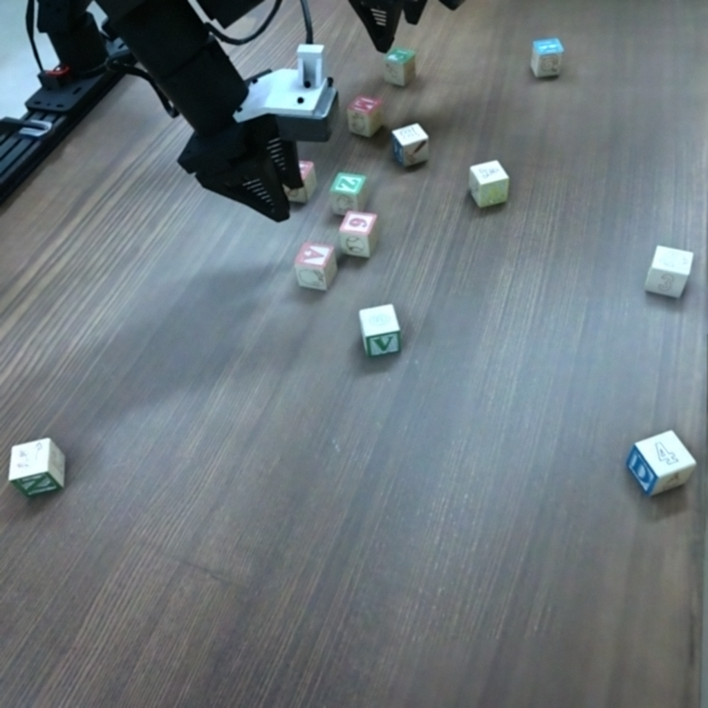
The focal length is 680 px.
If I'm looking through this camera, how far away is the white cube near (408,151)?
737 millimetres.
What depth would a depth sensor at the camera report for the alphabet cube near (371,117)?
778 millimetres.
Does pixel (167,193) appear closer to the camera than pixel (257,395) in this picture? (Y/N)
N.
